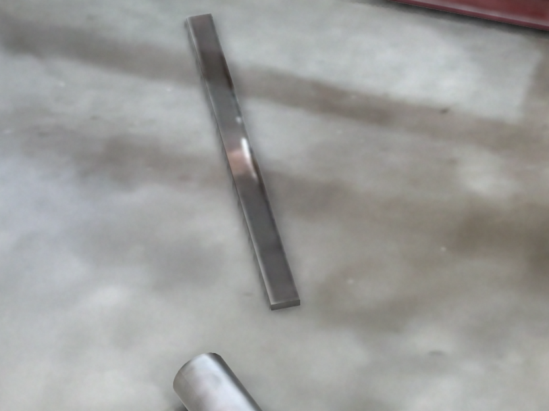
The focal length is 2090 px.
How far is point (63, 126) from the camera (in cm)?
130.7
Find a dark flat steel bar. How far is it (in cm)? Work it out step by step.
Location: (209, 39)
Edge pixels: (228, 165), (256, 157)
Apparent size = √((256 - 228)² + (165 - 157)²) = 29 px
True size ≈ 1.8 cm
Distance = focal length · true size / apparent size = 2090 · 1.8 / 29 = 129.7 cm
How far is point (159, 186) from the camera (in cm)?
126.7
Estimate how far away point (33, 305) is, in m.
1.20
